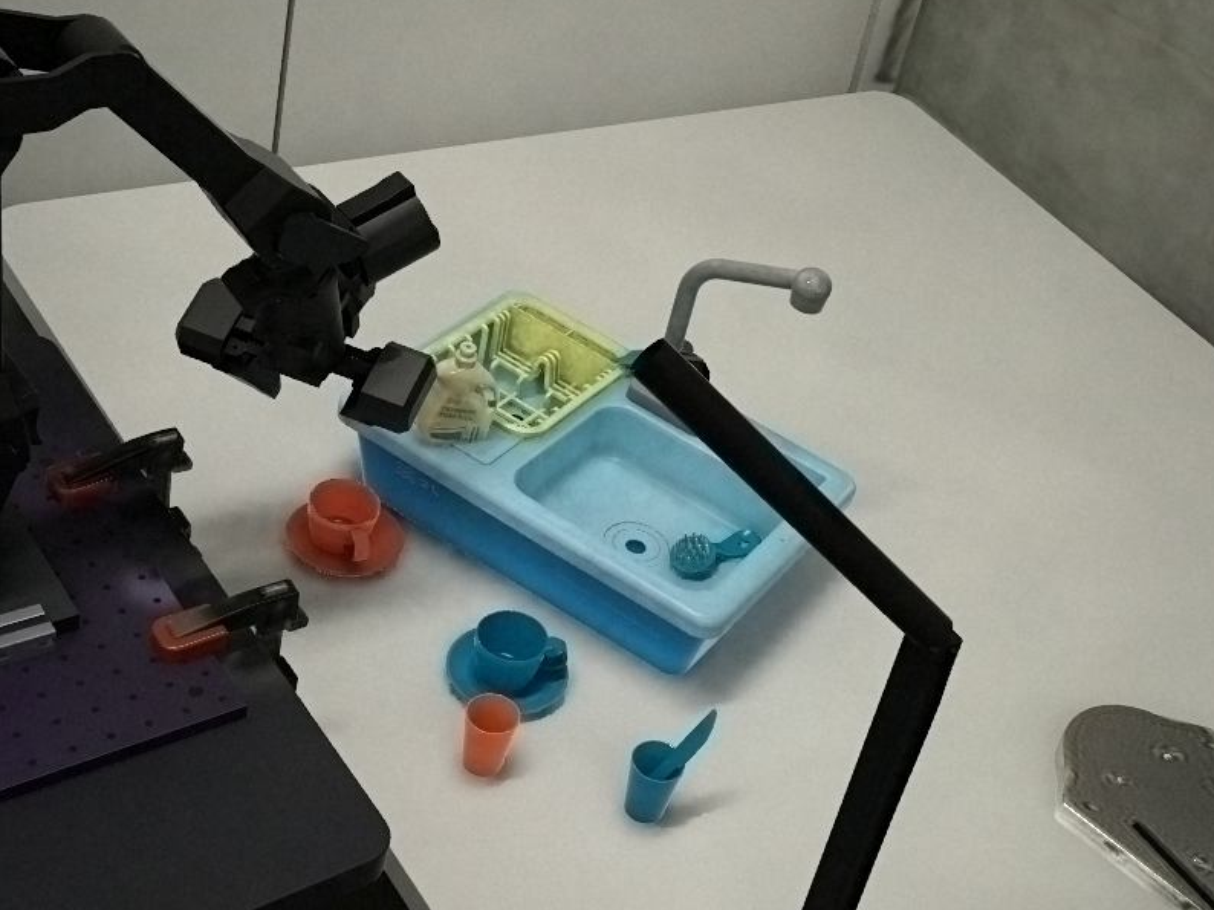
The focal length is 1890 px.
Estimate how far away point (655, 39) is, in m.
2.264
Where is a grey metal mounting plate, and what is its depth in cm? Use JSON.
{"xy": [1197, 811], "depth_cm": 157.0}
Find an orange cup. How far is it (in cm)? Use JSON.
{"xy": [485, 719], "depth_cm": 144.3}
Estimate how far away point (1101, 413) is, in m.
2.059
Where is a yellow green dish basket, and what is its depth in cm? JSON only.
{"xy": [564, 358], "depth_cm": 174.5}
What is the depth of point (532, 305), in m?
1.769
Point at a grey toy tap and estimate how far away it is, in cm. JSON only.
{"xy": [809, 288], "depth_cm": 156.3}
